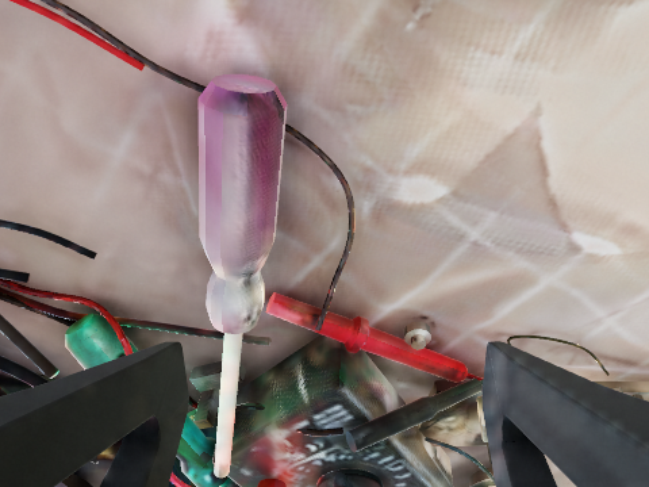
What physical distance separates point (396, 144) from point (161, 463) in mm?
112

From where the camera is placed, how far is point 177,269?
8.20 inches

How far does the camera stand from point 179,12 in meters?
0.149

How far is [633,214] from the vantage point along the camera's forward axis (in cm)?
18.0

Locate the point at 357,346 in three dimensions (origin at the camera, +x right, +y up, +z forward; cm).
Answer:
(1.3, -4.0, 21.4)

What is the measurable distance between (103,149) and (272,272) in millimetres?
70

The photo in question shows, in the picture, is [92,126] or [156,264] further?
[156,264]

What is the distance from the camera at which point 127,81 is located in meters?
0.162

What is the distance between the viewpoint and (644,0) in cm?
13.8

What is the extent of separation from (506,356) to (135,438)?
0.202ft

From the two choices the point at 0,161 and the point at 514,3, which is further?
the point at 0,161

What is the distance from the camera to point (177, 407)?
0.102 m

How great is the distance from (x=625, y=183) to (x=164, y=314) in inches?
6.88

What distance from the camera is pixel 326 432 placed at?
0.213 metres

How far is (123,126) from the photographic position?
0.172m

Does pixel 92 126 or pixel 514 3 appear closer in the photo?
pixel 514 3

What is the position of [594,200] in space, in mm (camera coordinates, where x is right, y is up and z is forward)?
(89, 14, 178)

